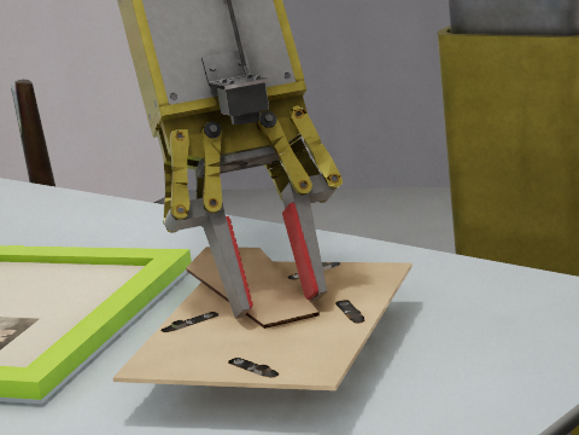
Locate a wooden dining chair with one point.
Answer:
[45, 175]

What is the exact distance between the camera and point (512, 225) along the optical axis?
4.356ft

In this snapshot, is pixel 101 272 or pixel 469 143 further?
pixel 469 143

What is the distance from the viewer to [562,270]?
1.315 metres

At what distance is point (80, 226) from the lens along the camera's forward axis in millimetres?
1202

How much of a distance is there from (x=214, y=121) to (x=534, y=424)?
0.865ft

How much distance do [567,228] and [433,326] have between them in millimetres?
397

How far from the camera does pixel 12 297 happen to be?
1.036 meters

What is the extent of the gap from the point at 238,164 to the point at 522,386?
21.5 cm

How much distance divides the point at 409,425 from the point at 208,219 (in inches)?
7.04

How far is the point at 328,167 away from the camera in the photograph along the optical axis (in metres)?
0.916

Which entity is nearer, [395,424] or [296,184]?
[395,424]

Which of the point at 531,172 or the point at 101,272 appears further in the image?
the point at 531,172

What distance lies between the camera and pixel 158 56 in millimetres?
907

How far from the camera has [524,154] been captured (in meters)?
1.299

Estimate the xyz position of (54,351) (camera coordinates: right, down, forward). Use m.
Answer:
(-0.141, 0.080, 0.924)

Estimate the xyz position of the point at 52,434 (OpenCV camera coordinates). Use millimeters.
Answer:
(-132, 120, 851)

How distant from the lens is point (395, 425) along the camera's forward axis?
81.4cm
